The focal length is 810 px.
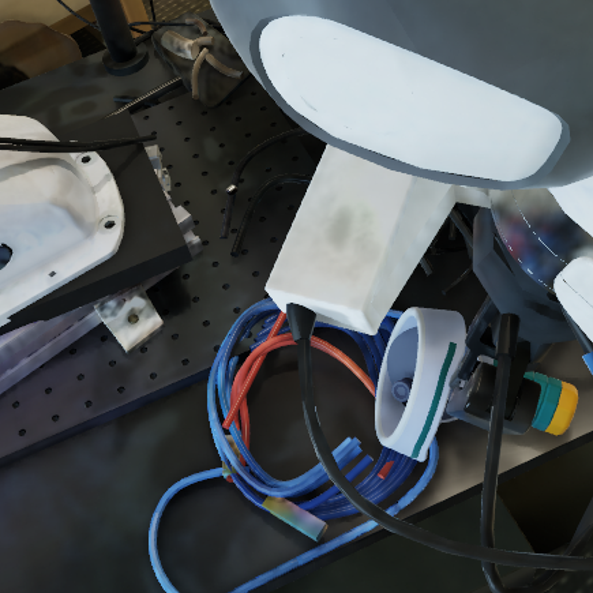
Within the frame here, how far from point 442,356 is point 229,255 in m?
0.238

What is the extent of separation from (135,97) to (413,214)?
57.8 cm

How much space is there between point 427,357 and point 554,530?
2.377ft

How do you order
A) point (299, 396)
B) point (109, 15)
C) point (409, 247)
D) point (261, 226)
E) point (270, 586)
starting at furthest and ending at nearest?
1. point (109, 15)
2. point (261, 226)
3. point (299, 396)
4. point (270, 586)
5. point (409, 247)

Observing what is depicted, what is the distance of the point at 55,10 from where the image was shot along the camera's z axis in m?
1.699

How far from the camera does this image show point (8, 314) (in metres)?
0.565

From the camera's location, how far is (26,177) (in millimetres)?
547

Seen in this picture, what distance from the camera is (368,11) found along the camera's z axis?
0.158 m

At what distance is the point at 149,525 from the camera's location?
0.534m

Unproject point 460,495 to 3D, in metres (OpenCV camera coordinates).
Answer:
(0.104, 0.127, 0.518)

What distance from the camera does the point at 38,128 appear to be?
589mm

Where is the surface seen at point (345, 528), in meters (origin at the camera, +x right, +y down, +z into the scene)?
(0.031, 0.147, 0.514)

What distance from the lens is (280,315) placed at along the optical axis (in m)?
0.589

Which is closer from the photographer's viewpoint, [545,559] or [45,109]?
[545,559]

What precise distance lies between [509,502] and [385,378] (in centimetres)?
65.3

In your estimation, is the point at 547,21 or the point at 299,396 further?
the point at 299,396

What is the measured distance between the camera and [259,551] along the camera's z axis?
513mm
